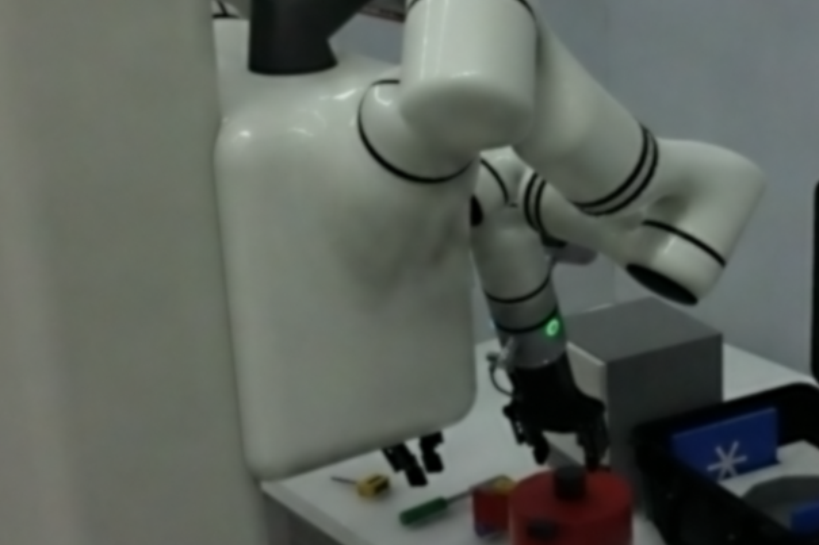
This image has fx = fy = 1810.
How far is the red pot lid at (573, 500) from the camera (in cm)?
174.8
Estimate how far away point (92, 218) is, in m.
1.138
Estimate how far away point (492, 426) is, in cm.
203.2
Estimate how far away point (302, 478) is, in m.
1.932
